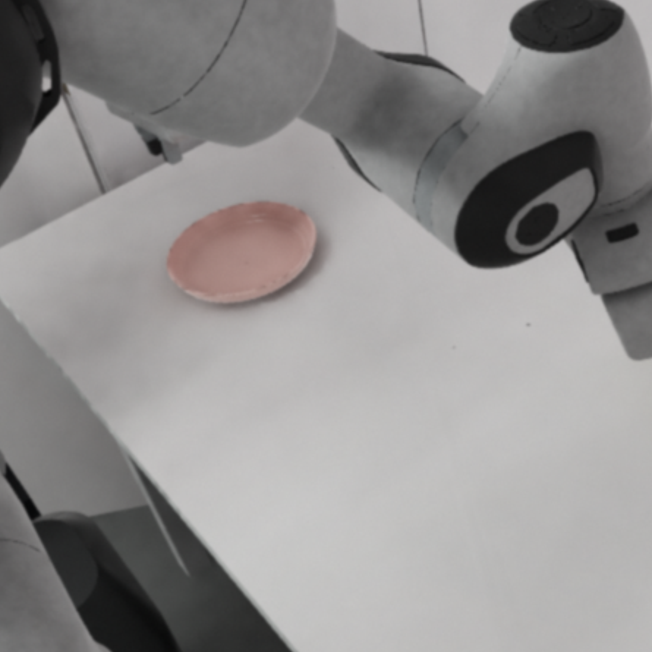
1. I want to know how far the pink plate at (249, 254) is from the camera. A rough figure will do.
49 inches.
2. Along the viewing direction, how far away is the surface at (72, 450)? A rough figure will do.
73 inches.
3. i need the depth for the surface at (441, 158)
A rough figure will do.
24 inches.
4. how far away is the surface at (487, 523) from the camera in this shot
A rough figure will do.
35 inches.
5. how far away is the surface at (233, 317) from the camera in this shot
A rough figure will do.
46 inches.
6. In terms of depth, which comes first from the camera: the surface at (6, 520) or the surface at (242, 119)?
The surface at (242, 119).
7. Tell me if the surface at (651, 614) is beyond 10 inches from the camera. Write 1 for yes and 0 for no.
1
